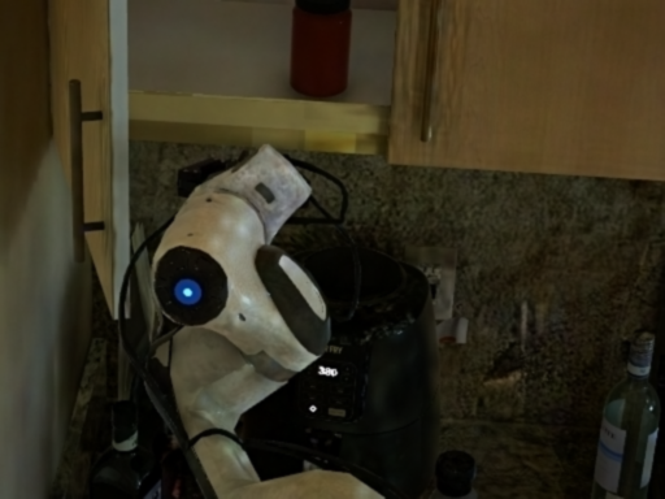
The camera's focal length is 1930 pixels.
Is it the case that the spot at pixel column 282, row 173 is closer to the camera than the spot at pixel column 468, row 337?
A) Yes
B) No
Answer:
A) Yes
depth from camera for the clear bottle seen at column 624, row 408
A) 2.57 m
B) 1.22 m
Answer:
A) 2.57 m
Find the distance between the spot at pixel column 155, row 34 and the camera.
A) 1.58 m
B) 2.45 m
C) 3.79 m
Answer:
B) 2.45 m
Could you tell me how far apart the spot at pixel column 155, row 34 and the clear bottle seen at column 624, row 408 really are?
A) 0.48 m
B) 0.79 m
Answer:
B) 0.79 m
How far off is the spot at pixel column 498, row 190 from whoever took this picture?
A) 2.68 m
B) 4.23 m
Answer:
A) 2.68 m
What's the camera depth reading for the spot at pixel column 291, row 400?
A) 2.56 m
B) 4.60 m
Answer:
A) 2.56 m
